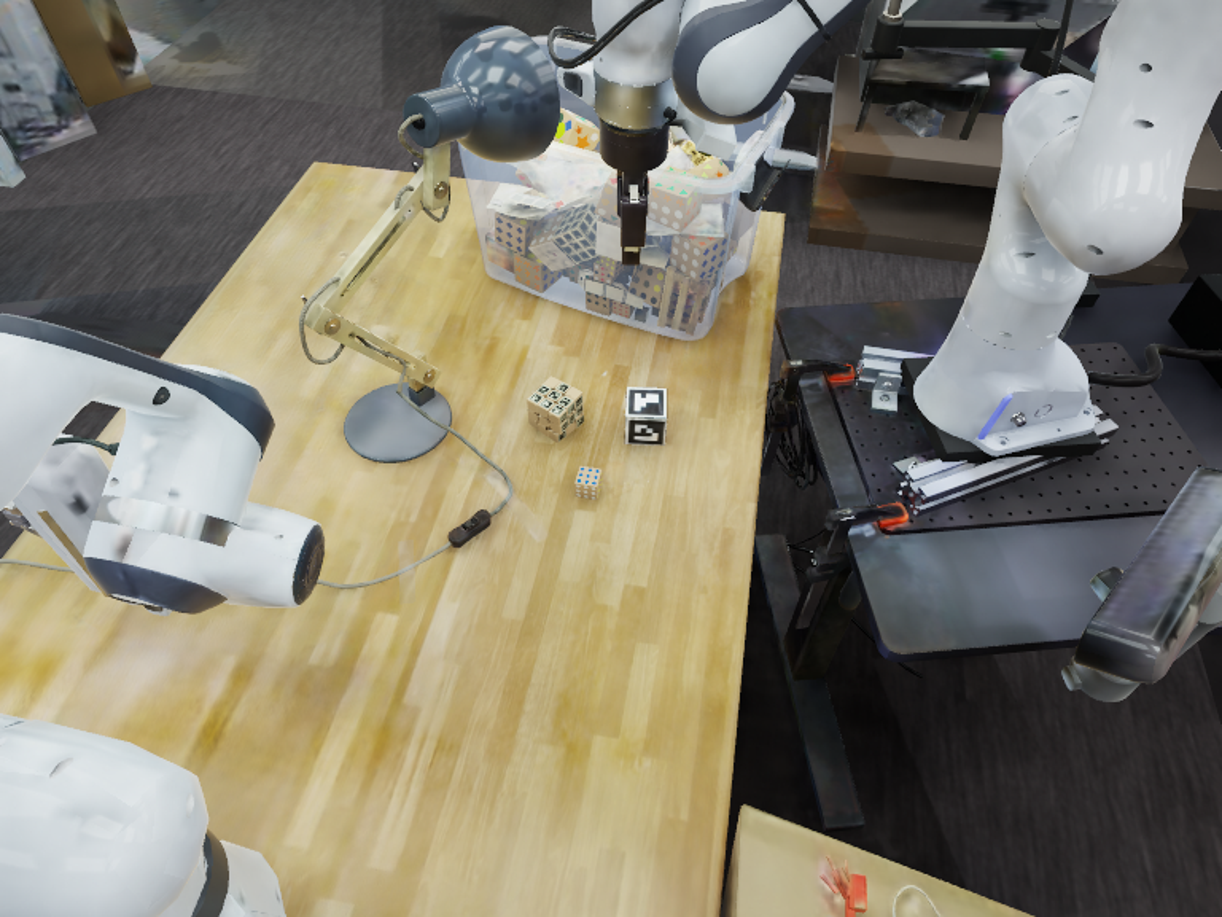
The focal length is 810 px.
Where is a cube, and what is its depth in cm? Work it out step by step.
Location: (552, 416)
Opposite edges: (536, 429), (577, 388)
Span in the image = √((577 − 536)² + (429 − 388)²) = 58 px
True span ≈ 8.3 cm
Distance = focal length × true span / span in the image = 810 × 8.3 / 58 = 115.9 cm
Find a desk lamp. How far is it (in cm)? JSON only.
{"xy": [470, 104], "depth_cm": 90.3}
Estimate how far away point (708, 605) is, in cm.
96.0
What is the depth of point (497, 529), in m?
1.029
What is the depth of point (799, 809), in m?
1.512
